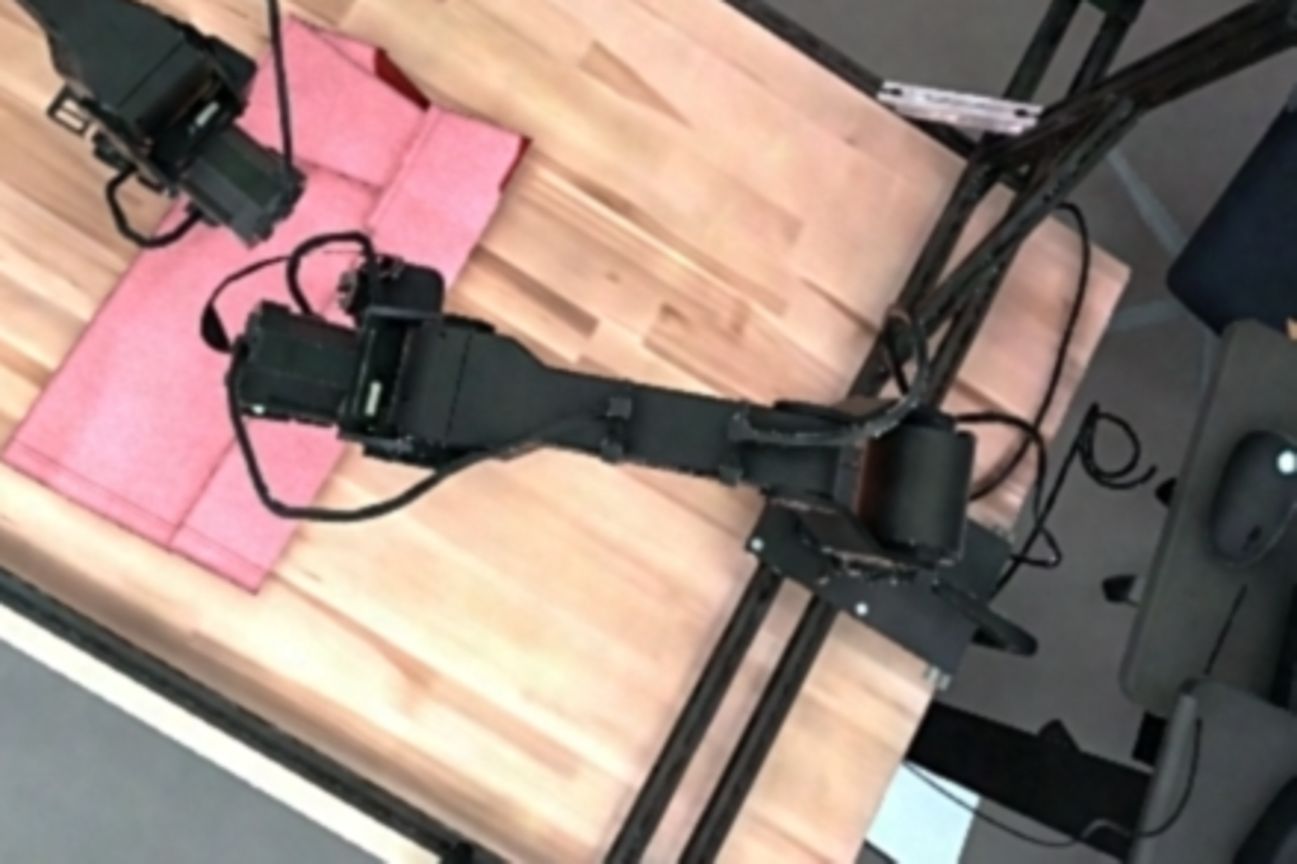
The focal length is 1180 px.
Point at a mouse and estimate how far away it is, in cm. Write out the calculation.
Location: (1248, 505)
Edge pixels: (1233, 565), (1278, 430)
Size in pixels = sqrt((1278 - 1233)**2 + (565 - 430)**2) = 142 px
Physical size ~ 12.1 cm
Depth = focal length * physical size / size in pixels = 1180 * 12.1 / 142 = 100.5 cm
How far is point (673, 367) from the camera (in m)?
1.008
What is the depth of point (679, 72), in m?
1.052
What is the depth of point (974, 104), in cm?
103.6
